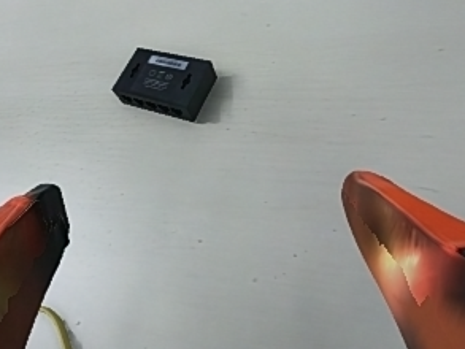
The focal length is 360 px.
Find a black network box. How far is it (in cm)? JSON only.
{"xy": [170, 75], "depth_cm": 32.7}
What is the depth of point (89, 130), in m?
0.353
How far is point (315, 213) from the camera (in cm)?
26.1
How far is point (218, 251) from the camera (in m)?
0.267
